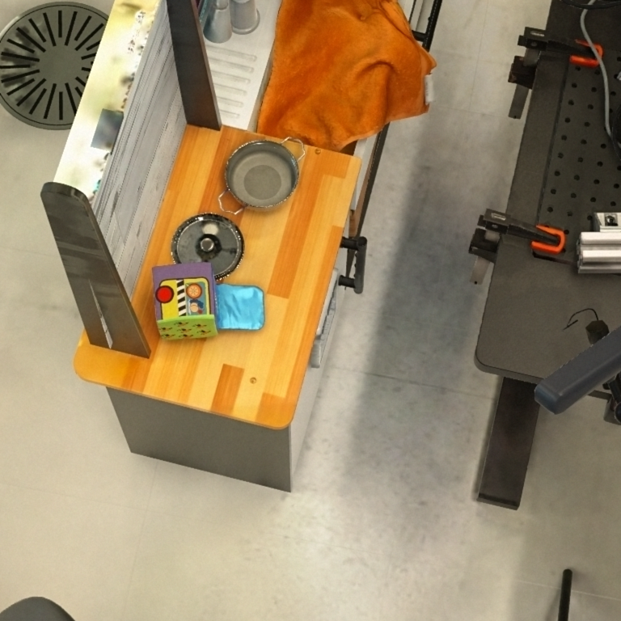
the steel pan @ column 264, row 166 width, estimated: 0.1 metres
